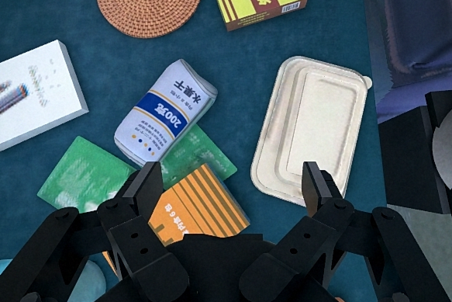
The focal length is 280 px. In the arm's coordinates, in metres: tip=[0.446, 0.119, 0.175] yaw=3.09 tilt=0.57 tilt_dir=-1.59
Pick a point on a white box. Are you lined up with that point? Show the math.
White box: at (56, 95)
Where the gripper would land: (243, 174)
Error right in the image ≈ -0.248 m
Error up in the image ≈ 0.101 m
Image right, in the arm's axes = (cos(yaw), sin(yaw)) = (cos(3.09), sin(3.09)) = (-0.999, 0.052)
Image up, in the arm's axes = (-sin(yaw), cos(yaw)) = (-0.052, -0.999)
Move = error right * image right + error up * image up = -0.248 * (-0.999, 0.052) + 0.101 * (-0.052, -0.999) = (0.242, -0.114) m
New position = tip + move = (0.446, 0.119) + (0.242, -0.114) = (0.688, 0.005) m
Distance to move = sqrt(0.242^2 + (-0.114)^2) = 0.268 m
Lined up (within 0.02 m)? 0.268 >= 0.02, so no
